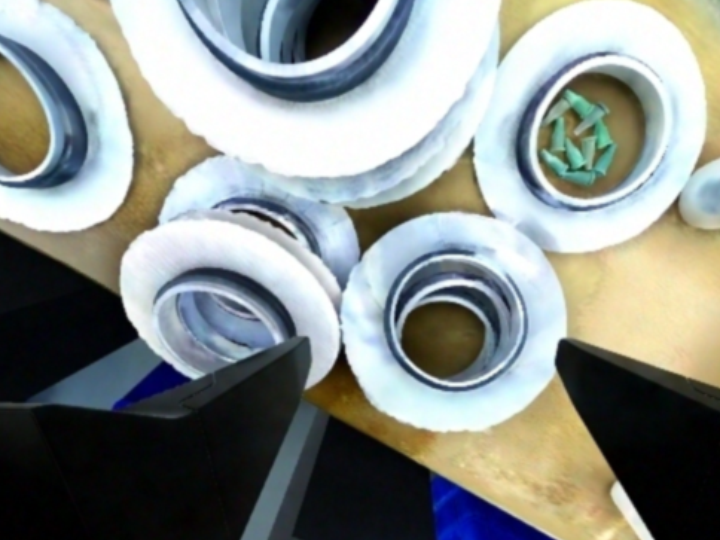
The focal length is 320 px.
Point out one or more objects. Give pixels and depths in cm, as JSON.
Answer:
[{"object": "white ring", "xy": [153, 278], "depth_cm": 16.7}, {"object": "single ring", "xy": [515, 197], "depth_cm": 16.1}]

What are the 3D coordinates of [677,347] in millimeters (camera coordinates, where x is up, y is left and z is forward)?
(-48, -197, 167)

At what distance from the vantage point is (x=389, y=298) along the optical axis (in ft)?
0.487

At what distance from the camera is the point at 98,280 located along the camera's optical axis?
0.207 m

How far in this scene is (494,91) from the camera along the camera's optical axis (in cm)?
15.2

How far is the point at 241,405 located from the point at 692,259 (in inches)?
9.13

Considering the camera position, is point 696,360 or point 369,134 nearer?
point 369,134

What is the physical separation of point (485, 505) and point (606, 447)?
1.018 metres

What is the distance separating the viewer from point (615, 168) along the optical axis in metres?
0.153

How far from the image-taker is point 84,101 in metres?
0.182

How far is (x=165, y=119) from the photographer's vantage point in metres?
0.181

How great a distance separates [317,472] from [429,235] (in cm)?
27.1

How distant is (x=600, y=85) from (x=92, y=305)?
0.545 metres

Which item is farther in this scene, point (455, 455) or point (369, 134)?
point (455, 455)

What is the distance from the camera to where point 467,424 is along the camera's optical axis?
0.144 metres

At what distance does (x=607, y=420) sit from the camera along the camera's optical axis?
7.0cm

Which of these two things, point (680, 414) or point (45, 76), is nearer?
point (680, 414)

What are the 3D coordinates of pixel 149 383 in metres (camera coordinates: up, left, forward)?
(-0.196, 0.339, 0.566)
